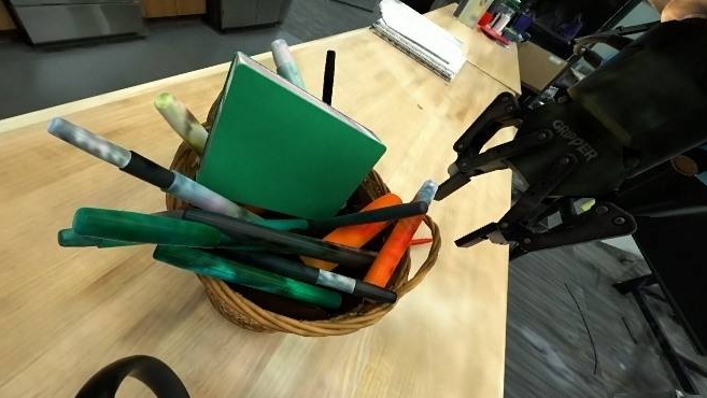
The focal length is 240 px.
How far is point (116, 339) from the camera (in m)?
0.185
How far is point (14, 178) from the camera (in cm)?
22.1
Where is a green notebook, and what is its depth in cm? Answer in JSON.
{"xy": [272, 129], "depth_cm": 13.1}
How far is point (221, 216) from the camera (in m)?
0.115
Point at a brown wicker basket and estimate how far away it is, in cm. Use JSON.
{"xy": [335, 325], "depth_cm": 12.6}
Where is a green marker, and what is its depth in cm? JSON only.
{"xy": [223, 267], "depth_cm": 11.9}
